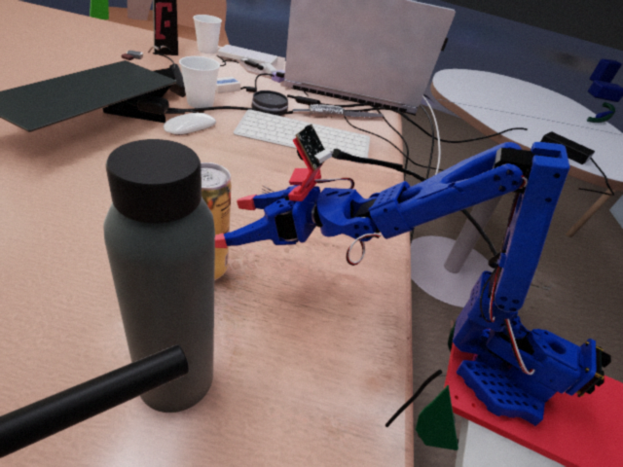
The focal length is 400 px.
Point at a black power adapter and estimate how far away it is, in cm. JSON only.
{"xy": [149, 102], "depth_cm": 79.1}
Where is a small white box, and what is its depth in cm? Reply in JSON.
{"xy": [233, 83], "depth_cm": 96.5}
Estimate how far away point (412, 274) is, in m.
1.669
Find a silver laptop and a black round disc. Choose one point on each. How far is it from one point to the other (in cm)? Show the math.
Silver laptop: at (400, 58), depth ≈ 94.6 cm
Black round disc: at (265, 101), depth ≈ 91.1 cm
Offset across the image ≈ 33.2 cm
Depth offset = 94.6 - 91.1 = 3.5 cm
Straight-line distance = √(offset across the image² + depth offset²) = √(33.2² + 3.5²) = 33.4 cm
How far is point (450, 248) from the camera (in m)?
1.842
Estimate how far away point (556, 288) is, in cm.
176.6
